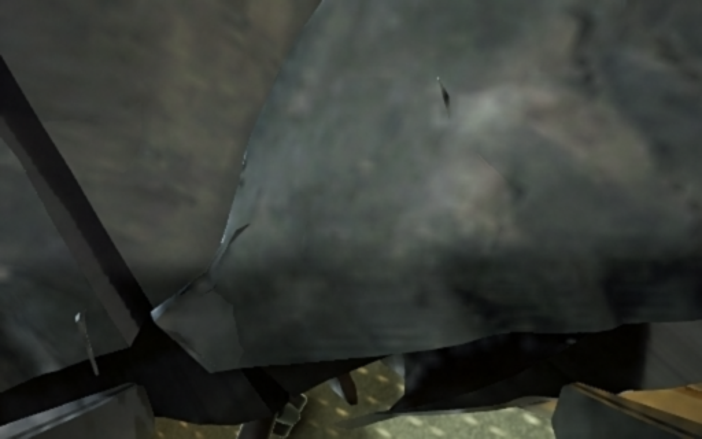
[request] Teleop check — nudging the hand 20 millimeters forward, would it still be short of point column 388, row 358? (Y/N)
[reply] Y
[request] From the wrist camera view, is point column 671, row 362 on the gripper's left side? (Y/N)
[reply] N
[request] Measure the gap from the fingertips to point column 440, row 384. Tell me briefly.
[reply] approx 42 millimeters
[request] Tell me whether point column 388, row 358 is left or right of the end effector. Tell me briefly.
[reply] Right, I think.
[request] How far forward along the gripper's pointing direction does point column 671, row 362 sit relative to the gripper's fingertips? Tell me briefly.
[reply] 14 millimeters or so.
